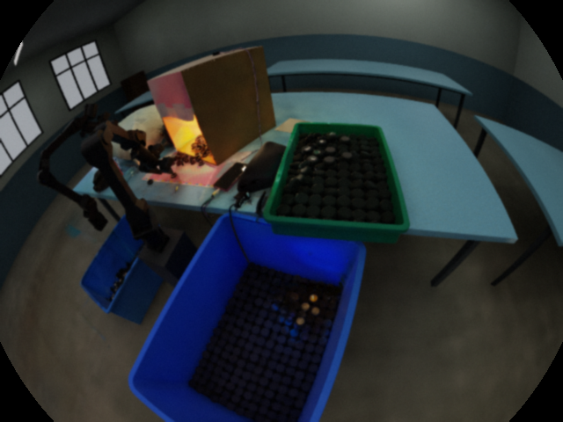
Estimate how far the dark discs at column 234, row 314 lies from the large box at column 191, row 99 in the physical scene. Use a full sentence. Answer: From the large box at column 191, row 99 to the dark discs at column 234, row 314 it is 81.4 cm.
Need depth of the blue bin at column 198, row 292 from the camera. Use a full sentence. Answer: From the look of it, the blue bin at column 198, row 292 is 60.1 cm from the camera.
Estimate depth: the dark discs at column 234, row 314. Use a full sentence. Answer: The range from the camera to the dark discs at column 234, row 314 is 73.3 cm.
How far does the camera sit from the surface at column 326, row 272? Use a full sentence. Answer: In camera coordinates, the surface at column 326, row 272 has a depth of 72.2 cm.
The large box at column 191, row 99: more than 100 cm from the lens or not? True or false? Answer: false
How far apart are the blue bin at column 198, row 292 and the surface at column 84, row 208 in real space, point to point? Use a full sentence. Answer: The straight-line distance between the blue bin at column 198, row 292 and the surface at column 84, row 208 is 63.3 cm.
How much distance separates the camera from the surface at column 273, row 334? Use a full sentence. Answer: The depth of the surface at column 273, row 334 is 66.6 cm.
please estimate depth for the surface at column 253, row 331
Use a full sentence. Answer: The camera is separated from the surface at column 253, row 331 by 67.9 cm.
